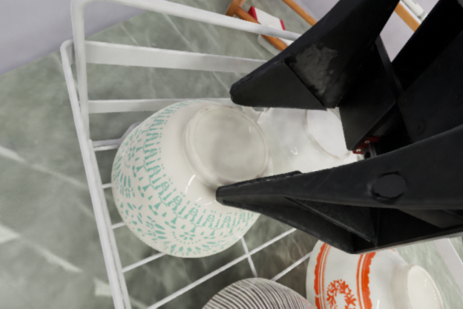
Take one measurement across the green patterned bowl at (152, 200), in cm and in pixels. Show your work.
Real span ~ 9.9 cm
Opposite edges: (165, 253), (214, 101)
Apparent span = sqrt((214 - 165)**2 + (253 - 101)**2) = 160 px
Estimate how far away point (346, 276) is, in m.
0.175
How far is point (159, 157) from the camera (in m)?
0.124
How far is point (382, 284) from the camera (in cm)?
16.8
